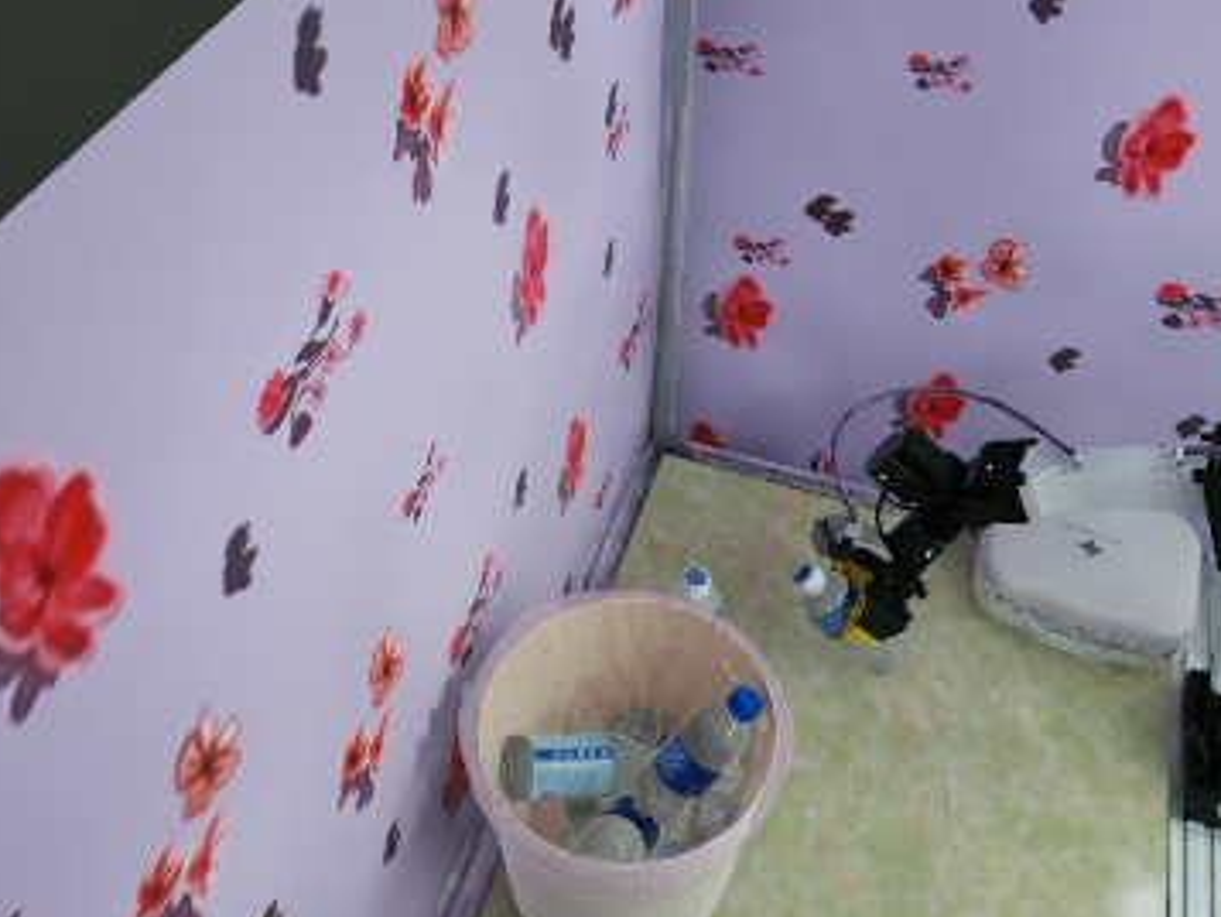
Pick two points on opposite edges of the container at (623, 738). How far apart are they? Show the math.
Actual size: about 28.0 cm
Edge pixels: (511, 626), (736, 851)
Apparent size = sqrt((736 - 511)^2 + (851 - 626)^2) = 318 px
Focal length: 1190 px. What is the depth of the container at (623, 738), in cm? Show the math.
Depth = focal length * actual size / apparent size = 1190 * 28.0 / 318 = 104.8 cm
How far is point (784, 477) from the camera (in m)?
1.666
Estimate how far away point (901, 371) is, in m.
1.504
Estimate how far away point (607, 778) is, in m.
1.092
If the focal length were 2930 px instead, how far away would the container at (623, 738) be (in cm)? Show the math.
Depth = focal length * actual size / apparent size = 2930 * 28.0 / 318 = 258.0 cm
